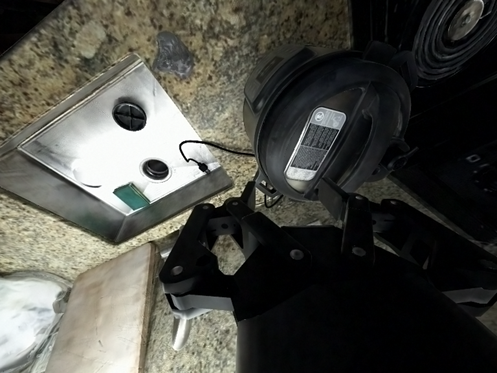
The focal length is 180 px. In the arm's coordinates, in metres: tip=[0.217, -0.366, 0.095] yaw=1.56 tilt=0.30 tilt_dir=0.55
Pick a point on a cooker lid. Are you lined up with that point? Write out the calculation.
Cooker lid: at (342, 129)
Spot straight below the gripper: (258, 131)
Offset right in the image ~ 0.104 m
Offset up in the image ~ 0.009 m
Image right, in the arm's axes = (cos(yaw), sin(yaw)) = (cos(1.56), sin(1.56)) = (0.011, 1.000)
Image up, in the arm's axes = (-sin(yaw), cos(yaw)) = (-1.000, 0.011)
Move = offset right * image right + offset up * image up = 0.104 * (0.011, 1.000) + 0.009 * (-1.000, 0.011) = (-0.008, 0.104) m
New position = tip + move = (0.217, -0.366) + (-0.008, 0.104) = (0.209, -0.262) m
Length of the move = sqrt((-0.008)**2 + 0.104**2) = 0.104 m
Lined up (within 0.02 m)? 0.104 >= 0.02, so no
